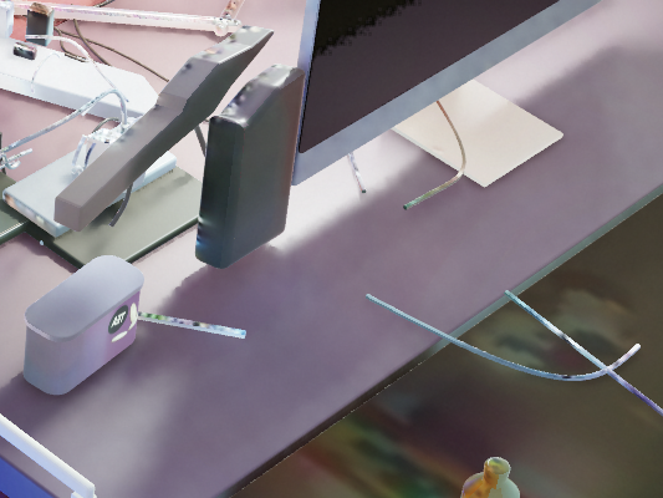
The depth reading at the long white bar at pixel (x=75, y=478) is 9.0 feet.
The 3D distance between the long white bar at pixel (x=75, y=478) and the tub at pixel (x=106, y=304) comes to 1.1 feet.
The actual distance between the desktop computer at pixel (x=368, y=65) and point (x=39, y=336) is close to 1.7 feet.
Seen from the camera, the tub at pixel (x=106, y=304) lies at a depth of 9.9 feet.
